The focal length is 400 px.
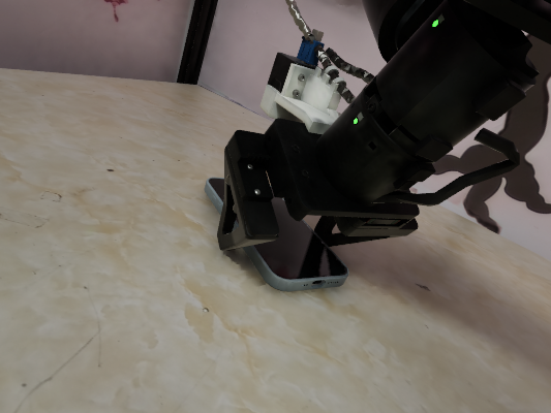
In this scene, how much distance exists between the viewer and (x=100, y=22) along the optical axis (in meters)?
0.633

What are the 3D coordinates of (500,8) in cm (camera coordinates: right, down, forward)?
(8.7, -7.6, 15.1)

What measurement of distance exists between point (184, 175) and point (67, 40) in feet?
1.256

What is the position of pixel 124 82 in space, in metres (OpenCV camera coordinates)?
(-0.232, -0.192, 0.613)

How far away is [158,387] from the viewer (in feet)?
0.584

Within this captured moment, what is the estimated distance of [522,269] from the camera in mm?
469

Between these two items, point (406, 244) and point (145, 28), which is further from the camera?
point (145, 28)

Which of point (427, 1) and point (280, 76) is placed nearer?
point (427, 1)

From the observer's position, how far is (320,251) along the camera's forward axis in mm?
318

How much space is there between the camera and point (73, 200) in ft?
0.937

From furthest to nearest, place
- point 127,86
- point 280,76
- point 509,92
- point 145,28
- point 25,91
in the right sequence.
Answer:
point 145,28 → point 127,86 → point 25,91 → point 280,76 → point 509,92

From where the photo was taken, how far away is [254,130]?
0.620 metres

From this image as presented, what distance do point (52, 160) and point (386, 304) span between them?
29.1cm

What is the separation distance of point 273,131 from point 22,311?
159 millimetres

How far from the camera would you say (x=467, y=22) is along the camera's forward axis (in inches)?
6.76

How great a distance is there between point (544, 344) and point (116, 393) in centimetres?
33.6

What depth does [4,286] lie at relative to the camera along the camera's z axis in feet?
0.655
